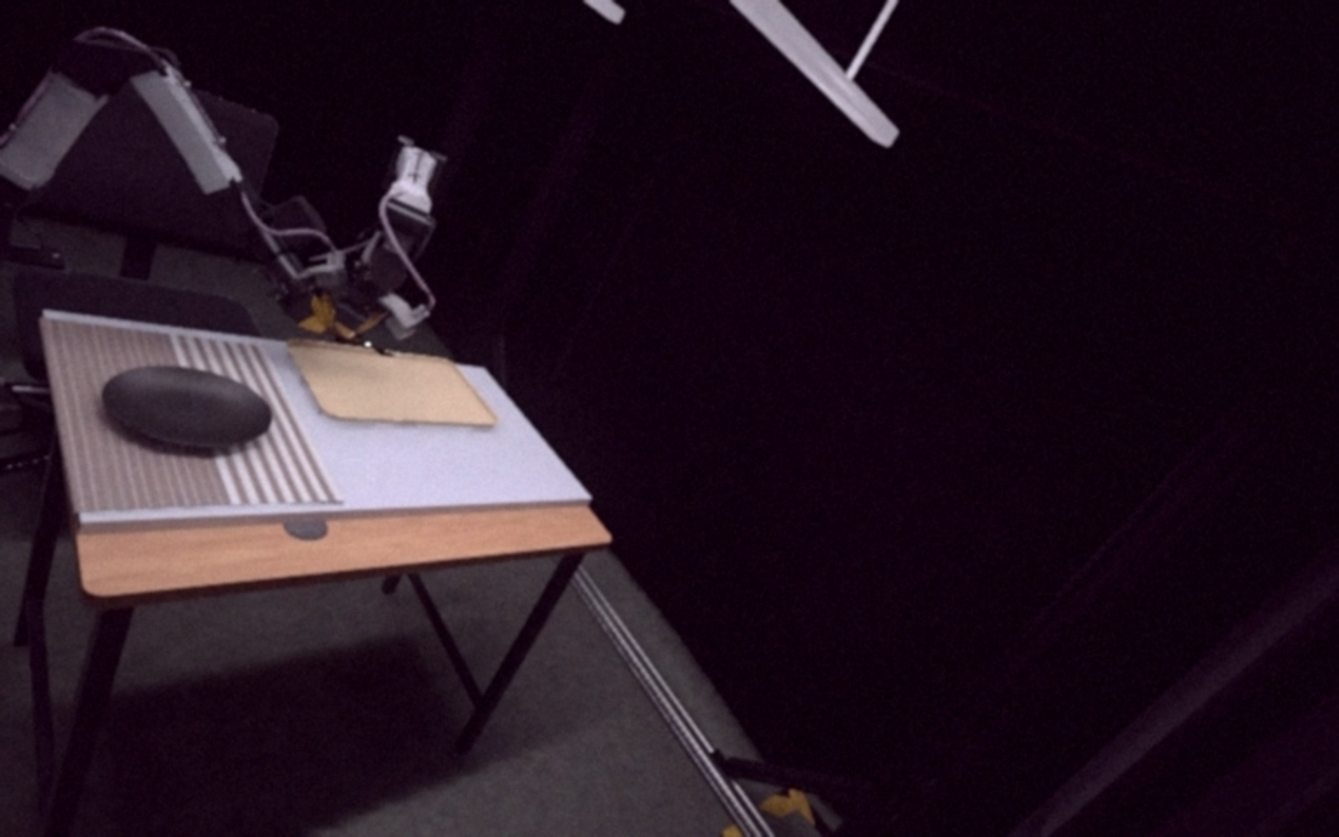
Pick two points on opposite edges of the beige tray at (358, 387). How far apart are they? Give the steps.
True size: about 38.5 cm
Edge pixels: (301, 377), (487, 403)
Size in the image = sqrt((487 - 301)^2 + (403 - 377)^2) = 188 px
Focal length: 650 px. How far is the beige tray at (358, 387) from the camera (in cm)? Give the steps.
Distance = focal length * true size / size in the image = 650 * 38.5 / 188 = 133.1 cm
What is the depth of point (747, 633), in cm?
207.0
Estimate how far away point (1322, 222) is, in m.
1.101
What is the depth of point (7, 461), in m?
1.479
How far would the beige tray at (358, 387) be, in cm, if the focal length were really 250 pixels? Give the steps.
Distance = focal length * true size / size in the image = 250 * 38.5 / 188 = 51.2 cm
